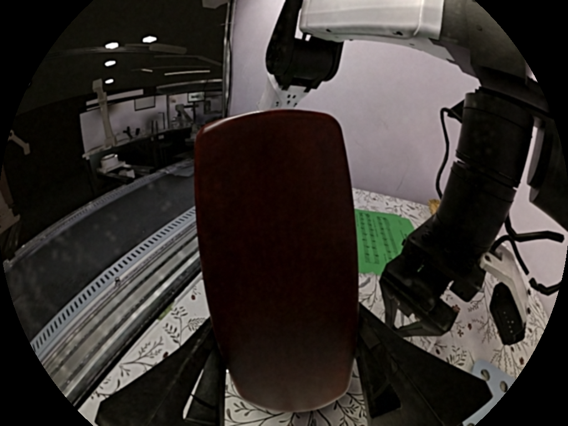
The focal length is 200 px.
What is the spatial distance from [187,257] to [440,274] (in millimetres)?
329

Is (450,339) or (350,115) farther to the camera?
(350,115)

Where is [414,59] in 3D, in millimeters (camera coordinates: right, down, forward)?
(392, -461, 369)

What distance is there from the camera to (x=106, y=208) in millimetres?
404

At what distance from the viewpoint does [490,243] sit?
0.081 m

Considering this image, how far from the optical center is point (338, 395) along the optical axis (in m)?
0.091

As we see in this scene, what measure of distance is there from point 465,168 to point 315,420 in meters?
0.231

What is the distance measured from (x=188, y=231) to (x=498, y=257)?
436 mm

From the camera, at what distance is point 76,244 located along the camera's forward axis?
0.856ft

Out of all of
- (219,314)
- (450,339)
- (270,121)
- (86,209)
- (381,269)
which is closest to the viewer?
(270,121)

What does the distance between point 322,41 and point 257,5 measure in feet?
1.840

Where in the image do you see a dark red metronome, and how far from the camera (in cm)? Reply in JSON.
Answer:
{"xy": [284, 189], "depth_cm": 4.9}

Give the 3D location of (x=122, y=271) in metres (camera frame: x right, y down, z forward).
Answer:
(-0.260, 0.094, 0.233)

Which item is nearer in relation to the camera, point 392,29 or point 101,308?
point 392,29

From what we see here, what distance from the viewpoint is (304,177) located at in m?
0.048

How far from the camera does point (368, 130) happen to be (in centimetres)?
53.7

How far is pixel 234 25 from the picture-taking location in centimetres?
49.4

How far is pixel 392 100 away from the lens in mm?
464
